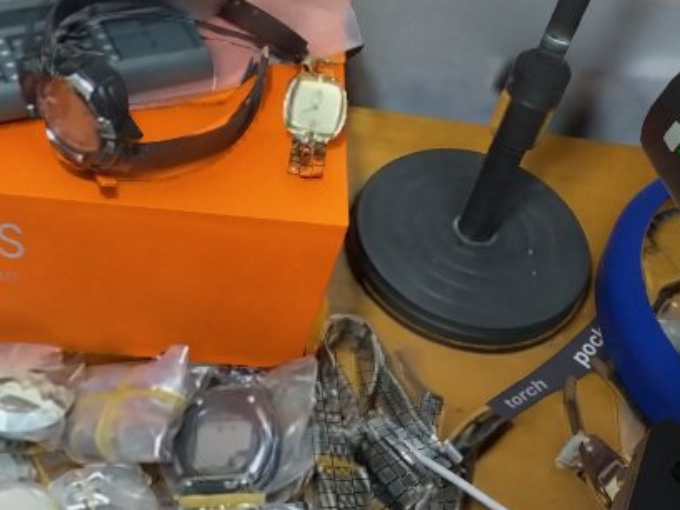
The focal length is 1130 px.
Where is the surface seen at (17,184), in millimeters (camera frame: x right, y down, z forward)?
(-110, -24, 382)

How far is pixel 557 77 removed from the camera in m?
0.455

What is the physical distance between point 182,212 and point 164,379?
0.255 ft

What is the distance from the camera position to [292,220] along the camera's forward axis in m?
0.394

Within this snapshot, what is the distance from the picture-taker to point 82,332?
0.454 metres

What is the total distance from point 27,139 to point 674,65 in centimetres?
34.1

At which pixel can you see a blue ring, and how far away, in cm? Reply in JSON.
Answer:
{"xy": [644, 364], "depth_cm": 47.6}

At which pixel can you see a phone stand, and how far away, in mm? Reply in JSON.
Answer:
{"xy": [459, 234], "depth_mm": 532}

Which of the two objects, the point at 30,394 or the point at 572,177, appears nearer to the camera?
the point at 30,394

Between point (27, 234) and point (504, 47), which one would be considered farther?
point (504, 47)

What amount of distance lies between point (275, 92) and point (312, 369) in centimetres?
11.3

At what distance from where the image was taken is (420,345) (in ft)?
1.652

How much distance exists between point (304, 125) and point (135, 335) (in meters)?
0.117

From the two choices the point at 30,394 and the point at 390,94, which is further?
the point at 390,94

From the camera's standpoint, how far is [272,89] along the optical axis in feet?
1.429

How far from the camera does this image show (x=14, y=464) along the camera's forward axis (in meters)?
0.411

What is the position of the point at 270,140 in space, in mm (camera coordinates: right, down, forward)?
(-26, -42, 417)

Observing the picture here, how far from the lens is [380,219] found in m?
0.530

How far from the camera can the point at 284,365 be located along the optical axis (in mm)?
460
